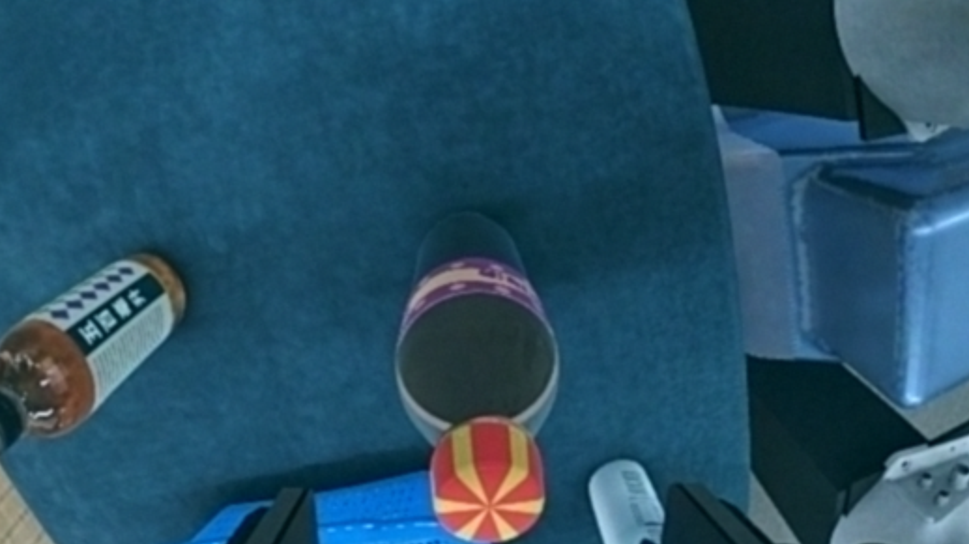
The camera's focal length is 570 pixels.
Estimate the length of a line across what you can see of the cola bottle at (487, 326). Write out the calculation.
Physical size ≈ 5.5 cm
Edges: (400, 333), (547, 322)
Size in the image = √((547 - 400)² + (333 - 322)²) = 147 px
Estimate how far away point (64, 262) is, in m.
0.371
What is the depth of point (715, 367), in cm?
40.0
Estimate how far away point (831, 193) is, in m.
0.443
